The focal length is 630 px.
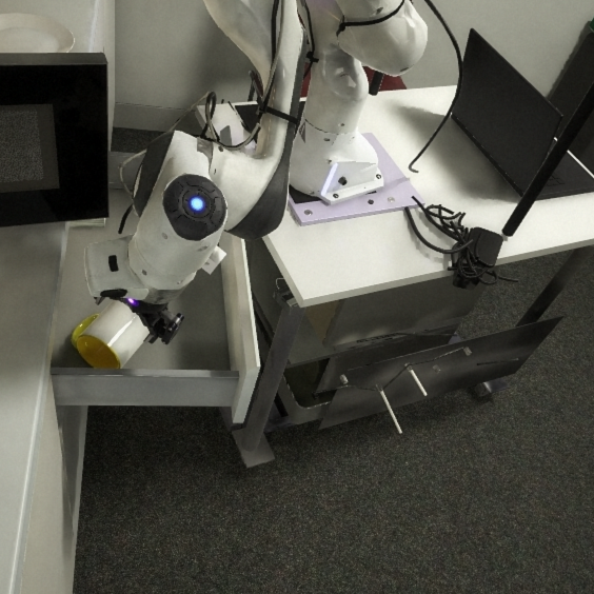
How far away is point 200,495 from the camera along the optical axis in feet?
5.27

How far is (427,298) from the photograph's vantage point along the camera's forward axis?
1.45 m

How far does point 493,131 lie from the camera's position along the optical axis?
1492 mm

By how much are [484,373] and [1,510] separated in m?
1.43

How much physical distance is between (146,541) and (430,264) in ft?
3.10

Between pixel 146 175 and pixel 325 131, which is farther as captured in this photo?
pixel 325 131

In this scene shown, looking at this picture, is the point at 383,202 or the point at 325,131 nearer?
the point at 325,131

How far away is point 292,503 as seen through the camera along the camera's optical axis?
1649mm

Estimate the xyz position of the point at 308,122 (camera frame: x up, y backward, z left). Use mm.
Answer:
(334, -1223, -20)

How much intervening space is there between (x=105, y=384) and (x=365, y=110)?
1.00m

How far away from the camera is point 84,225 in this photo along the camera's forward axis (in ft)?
3.88

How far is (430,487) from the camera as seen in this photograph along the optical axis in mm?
1780

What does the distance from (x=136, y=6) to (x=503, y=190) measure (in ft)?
5.04

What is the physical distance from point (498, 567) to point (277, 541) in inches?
23.45

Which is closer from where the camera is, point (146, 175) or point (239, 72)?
point (146, 175)

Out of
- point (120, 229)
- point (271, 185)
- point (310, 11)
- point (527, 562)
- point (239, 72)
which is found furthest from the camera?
point (239, 72)

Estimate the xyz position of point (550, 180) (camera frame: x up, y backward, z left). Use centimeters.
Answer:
(27.0, -151.7, -58.9)

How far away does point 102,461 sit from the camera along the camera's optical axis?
1607 millimetres

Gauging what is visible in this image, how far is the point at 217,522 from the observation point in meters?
1.57

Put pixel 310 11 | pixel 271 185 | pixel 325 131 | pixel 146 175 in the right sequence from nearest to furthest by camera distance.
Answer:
pixel 146 175, pixel 271 185, pixel 310 11, pixel 325 131

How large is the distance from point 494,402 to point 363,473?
549 millimetres

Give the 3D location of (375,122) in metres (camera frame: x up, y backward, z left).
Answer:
(0.422, -1.555, -0.188)

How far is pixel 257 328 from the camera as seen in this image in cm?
174.3
